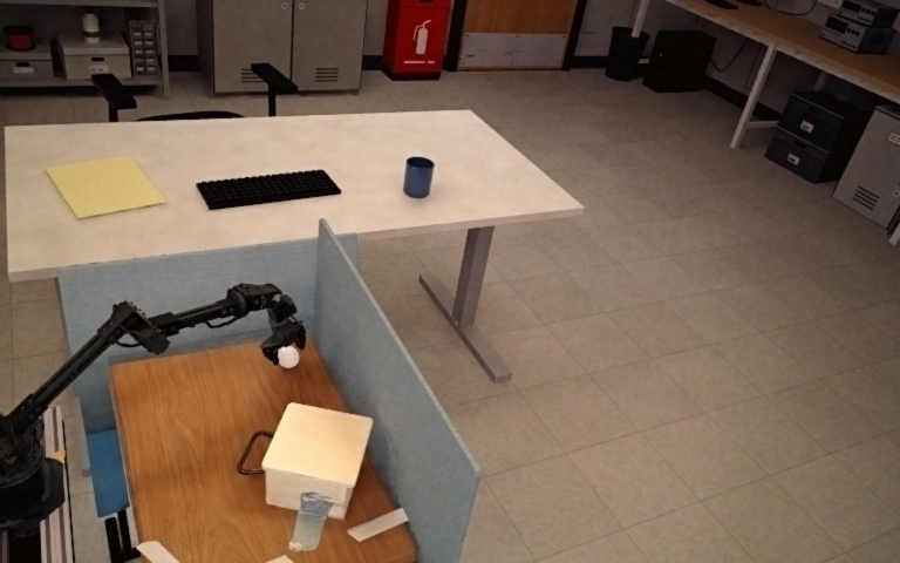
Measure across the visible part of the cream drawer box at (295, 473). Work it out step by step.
True size ≈ 16.0 cm
Opposite edges: (261, 464), (352, 490)
Size in the image = √((352 - 261)² + (490 - 464)²) = 95 px
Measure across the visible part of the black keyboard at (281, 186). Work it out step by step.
True size ≈ 35.5 cm
Opposite edges: (201, 196), (333, 181)
Size in the image = √((333 - 201)² + (196 - 181)²) = 133 px
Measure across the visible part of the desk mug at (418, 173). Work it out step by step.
True size ≈ 12.1 cm
Opposite edges: (415, 198), (421, 157)
Size in the image = √((421 - 415)² + (198 - 157)²) = 41 px
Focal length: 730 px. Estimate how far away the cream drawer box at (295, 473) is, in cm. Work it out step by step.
Depth = focal length · true size / size in the image = 730 · 16.0 / 95 = 122.9 cm
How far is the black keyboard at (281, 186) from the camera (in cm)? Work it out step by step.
Depth = focal length · true size / size in the image = 730 · 35.5 / 133 = 194.8 cm
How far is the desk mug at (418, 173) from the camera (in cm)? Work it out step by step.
Depth = focal length · true size / size in the image = 730 · 12.1 / 41 = 215.4 cm
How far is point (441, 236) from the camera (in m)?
3.36
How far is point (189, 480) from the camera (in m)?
1.24
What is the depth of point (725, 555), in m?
2.11
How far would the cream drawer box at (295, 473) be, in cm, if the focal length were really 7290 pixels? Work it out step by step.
Depth = focal length · true size / size in the image = 7290 · 16.0 / 95 = 1227.8 cm
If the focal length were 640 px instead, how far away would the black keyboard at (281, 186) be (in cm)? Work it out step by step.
Depth = focal length · true size / size in the image = 640 · 35.5 / 133 = 170.8 cm
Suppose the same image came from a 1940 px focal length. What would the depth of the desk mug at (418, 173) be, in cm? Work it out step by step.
Depth = focal length · true size / size in the image = 1940 · 12.1 / 41 = 572.5 cm
